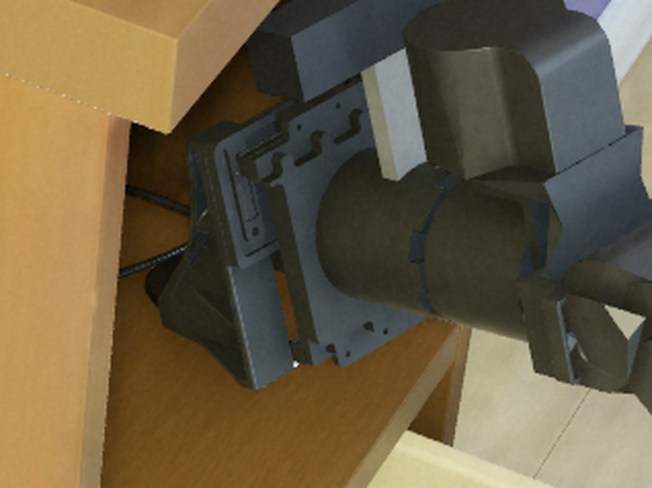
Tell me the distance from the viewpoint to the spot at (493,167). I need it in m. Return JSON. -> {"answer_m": 1.40}
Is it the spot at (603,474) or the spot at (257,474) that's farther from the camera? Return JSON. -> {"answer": "spot at (603,474)"}
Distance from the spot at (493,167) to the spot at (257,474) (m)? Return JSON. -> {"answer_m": 0.19}
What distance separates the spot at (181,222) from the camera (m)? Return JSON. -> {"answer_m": 1.63}
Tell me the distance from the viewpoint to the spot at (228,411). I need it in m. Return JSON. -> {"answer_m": 1.55}
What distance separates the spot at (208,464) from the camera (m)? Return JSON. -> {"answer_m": 1.53}
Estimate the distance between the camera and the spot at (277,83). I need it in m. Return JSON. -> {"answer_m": 1.43}
